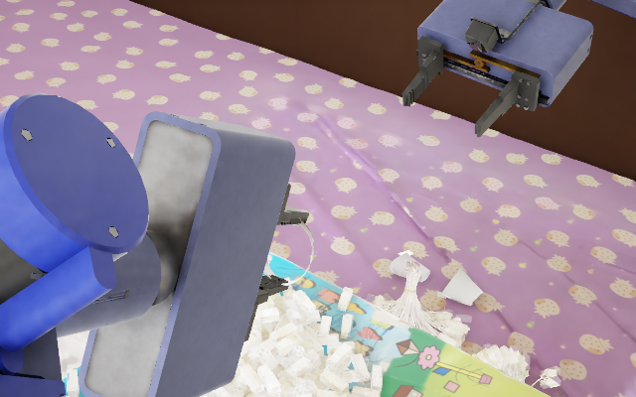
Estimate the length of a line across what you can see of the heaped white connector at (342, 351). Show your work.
Physical size ≈ 2.5 cm
Edge pixels: (332, 364), (349, 345)
Apparent size = √((349 − 332)² + (364 − 345)²) = 25 px
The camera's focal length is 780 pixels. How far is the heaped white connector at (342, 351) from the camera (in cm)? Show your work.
Distance from the camera = focal length × physical size / apparent size = 780 × 2.5 / 25 = 78.0 cm
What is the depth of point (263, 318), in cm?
73.9
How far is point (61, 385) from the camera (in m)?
0.231
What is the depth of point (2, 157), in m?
0.204
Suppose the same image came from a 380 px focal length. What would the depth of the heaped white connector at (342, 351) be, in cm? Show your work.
Distance from the camera = focal length × physical size / apparent size = 380 × 2.5 / 25 = 38.0 cm
